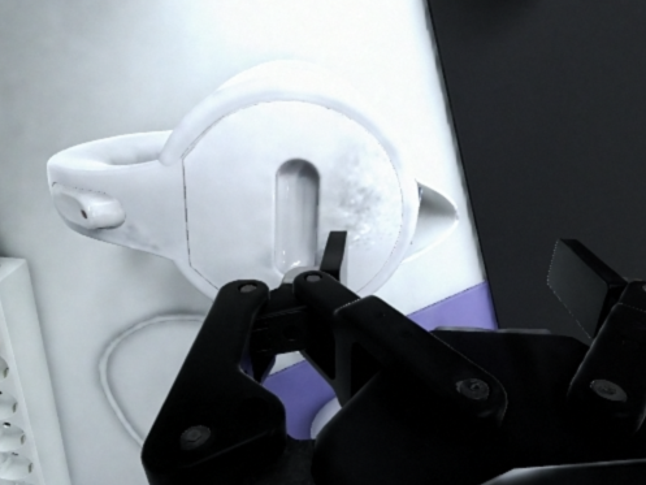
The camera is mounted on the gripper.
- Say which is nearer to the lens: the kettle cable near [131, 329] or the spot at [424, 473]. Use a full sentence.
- Of the kettle cable near [131, 329] and the spot at [424, 473], the lower depth value goes to the spot at [424, 473].
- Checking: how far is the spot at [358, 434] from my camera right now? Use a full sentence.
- Looking through the camera, the spot at [358, 434] is about 6.8 cm away.
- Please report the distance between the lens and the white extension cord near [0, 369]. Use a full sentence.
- Looking through the camera, the white extension cord near [0, 369] is about 37.1 cm away.
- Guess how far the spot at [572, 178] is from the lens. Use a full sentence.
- From the look of it, the spot at [572, 178] is 33.5 cm from the camera.
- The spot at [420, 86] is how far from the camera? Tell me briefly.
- The depth at the spot at [420, 86] is 30.4 cm.
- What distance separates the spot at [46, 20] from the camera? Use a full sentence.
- The spot at [46, 20] has a depth from the camera of 27.7 cm.
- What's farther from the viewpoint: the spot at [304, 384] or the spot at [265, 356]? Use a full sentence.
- Between the spot at [304, 384] and the spot at [265, 356], the more distant from the lens is the spot at [304, 384].
